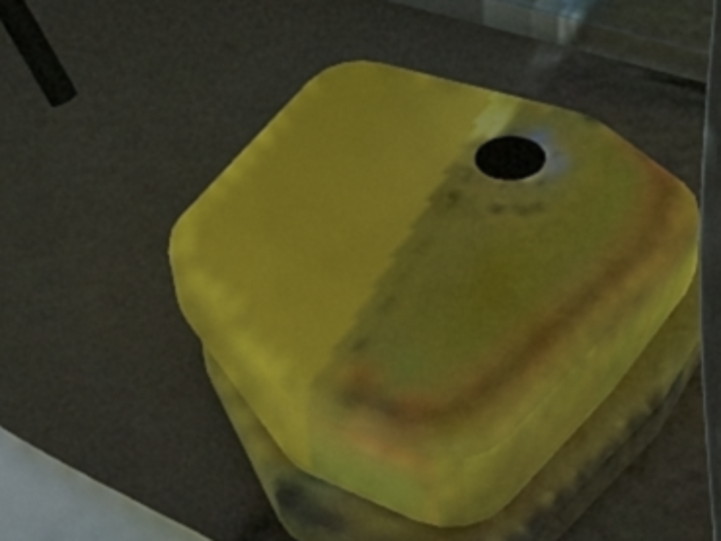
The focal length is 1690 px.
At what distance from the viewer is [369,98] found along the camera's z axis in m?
0.839

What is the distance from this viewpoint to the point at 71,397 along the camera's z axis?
2.624 feet

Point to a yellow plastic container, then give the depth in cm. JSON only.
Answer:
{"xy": [343, 261], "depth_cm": 74.6}

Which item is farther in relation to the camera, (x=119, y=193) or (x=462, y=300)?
(x=119, y=193)

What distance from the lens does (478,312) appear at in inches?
28.15

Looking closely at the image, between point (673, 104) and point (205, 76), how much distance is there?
272 millimetres

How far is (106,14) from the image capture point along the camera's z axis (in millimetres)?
1054

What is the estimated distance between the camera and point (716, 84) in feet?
1.053

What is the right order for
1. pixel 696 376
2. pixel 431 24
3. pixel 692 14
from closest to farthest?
pixel 696 376 → pixel 692 14 → pixel 431 24

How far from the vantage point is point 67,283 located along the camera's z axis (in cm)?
86.3

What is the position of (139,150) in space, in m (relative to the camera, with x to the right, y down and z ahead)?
(-0.122, -0.066, 0.945)

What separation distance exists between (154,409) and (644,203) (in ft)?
0.806

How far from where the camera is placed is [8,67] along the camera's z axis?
1.016 metres

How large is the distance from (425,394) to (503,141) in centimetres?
17.2

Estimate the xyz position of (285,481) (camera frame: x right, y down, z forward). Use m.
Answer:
(-0.032, 0.090, 0.716)

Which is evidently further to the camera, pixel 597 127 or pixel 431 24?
pixel 431 24

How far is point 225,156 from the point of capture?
0.936m

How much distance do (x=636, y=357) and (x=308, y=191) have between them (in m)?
0.169
